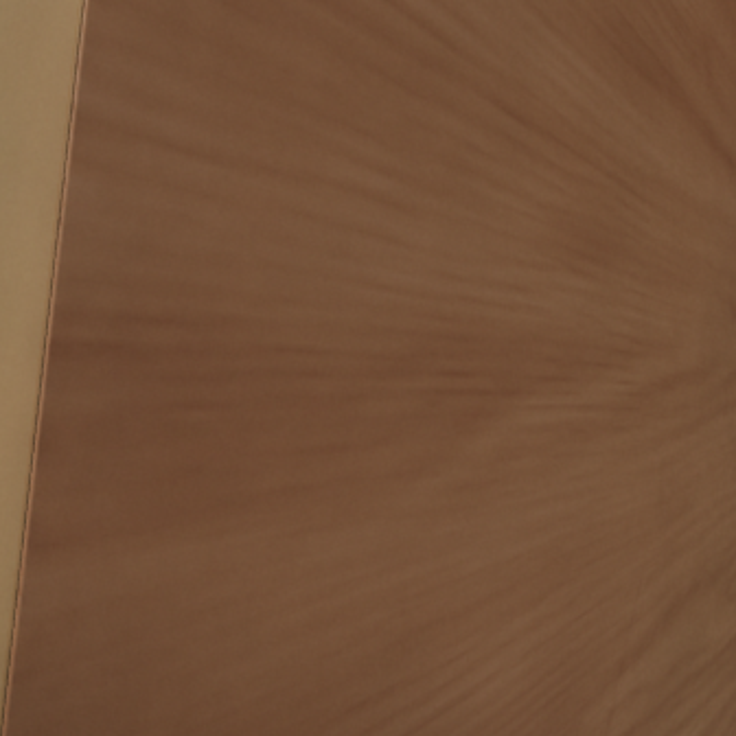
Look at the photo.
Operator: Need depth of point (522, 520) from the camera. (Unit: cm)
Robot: ~25.8 cm
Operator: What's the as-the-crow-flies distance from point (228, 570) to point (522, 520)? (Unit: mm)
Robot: ~122 mm
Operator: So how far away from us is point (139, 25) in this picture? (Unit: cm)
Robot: ~12.5 cm
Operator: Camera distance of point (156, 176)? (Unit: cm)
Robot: ~13.1 cm
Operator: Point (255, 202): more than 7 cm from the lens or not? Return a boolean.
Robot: true
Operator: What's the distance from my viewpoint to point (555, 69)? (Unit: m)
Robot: ~0.242 m
